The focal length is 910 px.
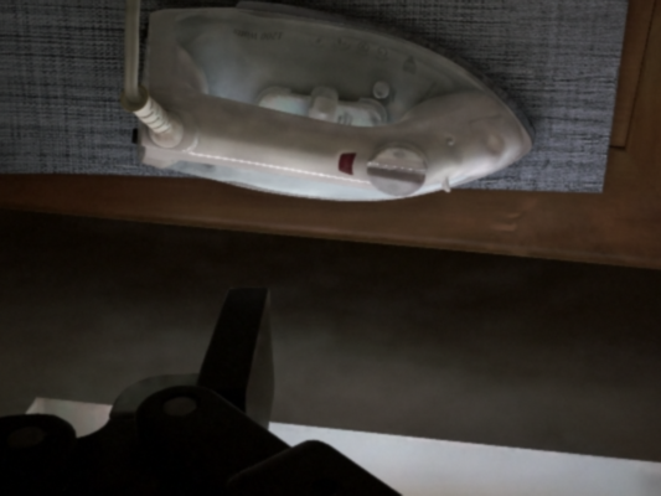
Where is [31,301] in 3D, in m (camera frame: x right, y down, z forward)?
(-0.220, 0.040, 0.669)

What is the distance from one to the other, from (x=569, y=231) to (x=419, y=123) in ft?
0.559

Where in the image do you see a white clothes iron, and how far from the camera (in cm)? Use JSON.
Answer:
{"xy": [226, 67], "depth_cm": 52.8}

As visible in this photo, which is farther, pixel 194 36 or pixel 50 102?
pixel 50 102

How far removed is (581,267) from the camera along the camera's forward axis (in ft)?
2.760

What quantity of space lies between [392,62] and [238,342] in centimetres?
42.3

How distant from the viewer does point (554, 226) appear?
24.11 inches

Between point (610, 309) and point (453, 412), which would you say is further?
point (610, 309)

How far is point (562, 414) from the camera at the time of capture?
588mm

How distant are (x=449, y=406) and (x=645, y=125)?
0.221m

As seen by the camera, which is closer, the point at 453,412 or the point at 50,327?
the point at 453,412

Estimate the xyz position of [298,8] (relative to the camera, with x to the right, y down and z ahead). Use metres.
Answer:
(-0.020, -0.147, 0.555)

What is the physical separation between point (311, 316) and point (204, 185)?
141 mm

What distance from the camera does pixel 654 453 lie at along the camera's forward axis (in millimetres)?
555

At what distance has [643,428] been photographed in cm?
58.1

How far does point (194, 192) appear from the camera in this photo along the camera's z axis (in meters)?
0.616

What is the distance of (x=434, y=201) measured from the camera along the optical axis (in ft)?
2.001

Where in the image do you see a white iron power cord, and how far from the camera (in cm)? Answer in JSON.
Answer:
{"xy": [132, 45], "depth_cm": 41.6}

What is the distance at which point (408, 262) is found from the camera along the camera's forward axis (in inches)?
31.99
